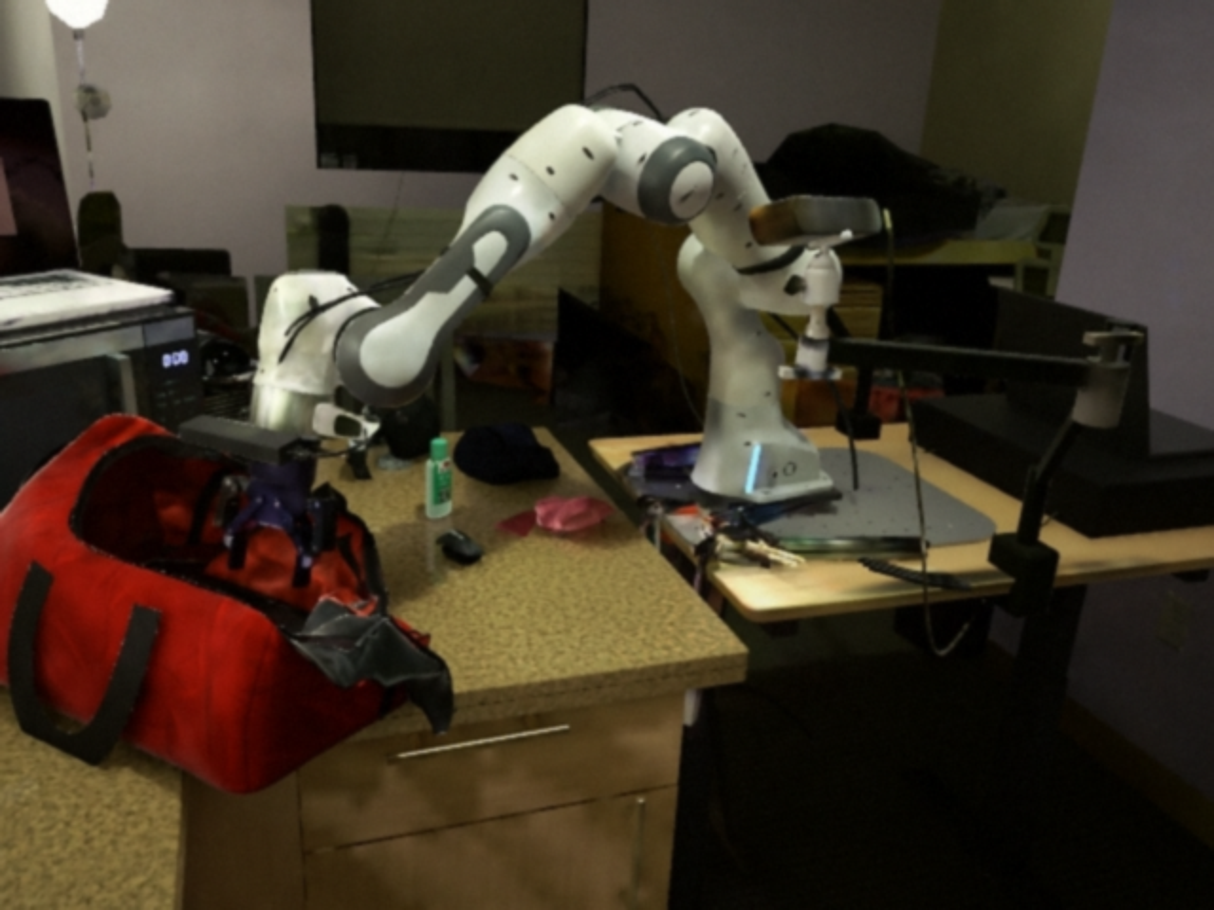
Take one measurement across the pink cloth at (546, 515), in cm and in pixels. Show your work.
True size ≈ 16.5 cm
Endpoints: (497, 523), (610, 505)
Size in the image = √((610 − 497)² + (523 − 505)²) = 114 px
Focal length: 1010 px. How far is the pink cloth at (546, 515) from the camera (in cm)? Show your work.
Depth = focal length × true size ÷ size in the image = 1010 × 16.5 ÷ 114 = 146.2 cm
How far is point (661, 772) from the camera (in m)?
1.214
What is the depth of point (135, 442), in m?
1.117
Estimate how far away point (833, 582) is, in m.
1.365
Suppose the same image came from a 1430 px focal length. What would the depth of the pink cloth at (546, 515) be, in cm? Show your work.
Depth = focal length × true size ÷ size in the image = 1430 × 16.5 ÷ 114 = 207.0 cm
